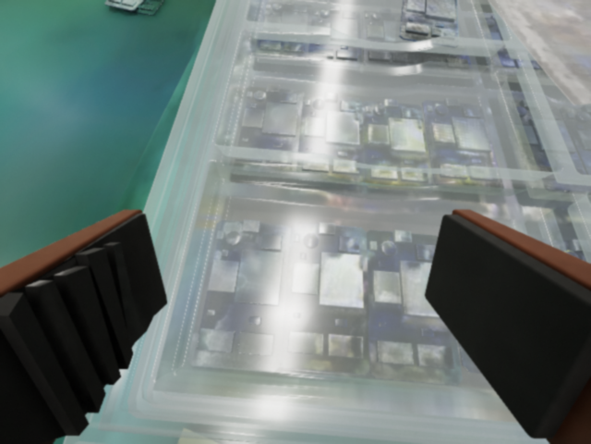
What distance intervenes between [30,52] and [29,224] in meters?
0.191

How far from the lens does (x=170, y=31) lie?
0.262 m

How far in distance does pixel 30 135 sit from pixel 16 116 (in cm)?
2.9

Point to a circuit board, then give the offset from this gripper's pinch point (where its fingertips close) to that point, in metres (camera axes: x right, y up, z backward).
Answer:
(144,8), offset (-0.161, 0.236, -0.204)

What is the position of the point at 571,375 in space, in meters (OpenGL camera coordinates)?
(0.037, -0.021, -0.035)

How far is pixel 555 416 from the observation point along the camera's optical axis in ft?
0.124

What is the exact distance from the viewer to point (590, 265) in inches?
1.54

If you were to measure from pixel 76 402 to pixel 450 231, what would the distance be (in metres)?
0.079

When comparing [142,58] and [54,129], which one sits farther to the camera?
[142,58]

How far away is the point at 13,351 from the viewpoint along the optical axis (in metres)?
0.033

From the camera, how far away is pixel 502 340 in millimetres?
46

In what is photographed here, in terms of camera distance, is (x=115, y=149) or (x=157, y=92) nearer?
(x=115, y=149)

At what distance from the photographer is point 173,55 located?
9.77 inches

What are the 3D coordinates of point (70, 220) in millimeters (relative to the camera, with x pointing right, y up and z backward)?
(-158, 1, -179)

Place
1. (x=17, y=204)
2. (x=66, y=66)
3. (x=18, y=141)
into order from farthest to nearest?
(x=66, y=66) > (x=18, y=141) > (x=17, y=204)

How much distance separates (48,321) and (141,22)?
0.344m

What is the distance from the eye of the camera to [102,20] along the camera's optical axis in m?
0.267

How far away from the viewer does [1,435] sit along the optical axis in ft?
0.104
